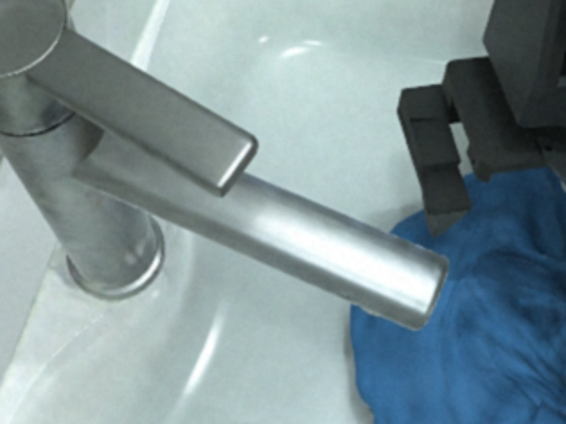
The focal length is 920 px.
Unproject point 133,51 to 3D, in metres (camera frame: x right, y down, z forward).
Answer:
(-0.085, -0.091, 0.516)

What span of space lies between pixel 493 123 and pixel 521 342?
5.03 inches

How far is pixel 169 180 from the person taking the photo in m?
0.330

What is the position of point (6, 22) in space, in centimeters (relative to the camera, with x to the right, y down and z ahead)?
(-8.5, -5.8, 27.9)

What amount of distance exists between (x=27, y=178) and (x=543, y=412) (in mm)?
286

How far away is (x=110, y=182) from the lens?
33.1 centimetres

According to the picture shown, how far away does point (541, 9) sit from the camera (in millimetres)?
355

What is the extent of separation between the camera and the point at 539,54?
0.363 meters

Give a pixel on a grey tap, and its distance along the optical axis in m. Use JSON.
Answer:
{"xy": [42, 78], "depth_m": 0.272}

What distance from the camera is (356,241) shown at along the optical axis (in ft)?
1.055

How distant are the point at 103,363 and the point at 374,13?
0.935ft

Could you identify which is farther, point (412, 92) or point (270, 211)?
point (412, 92)

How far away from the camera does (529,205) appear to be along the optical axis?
0.525m

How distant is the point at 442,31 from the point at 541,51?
0.792 feet

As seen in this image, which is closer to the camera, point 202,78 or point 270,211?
point 270,211

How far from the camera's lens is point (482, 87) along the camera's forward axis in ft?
1.421

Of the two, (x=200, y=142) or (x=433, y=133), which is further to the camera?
(x=433, y=133)

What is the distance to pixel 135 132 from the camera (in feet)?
0.867
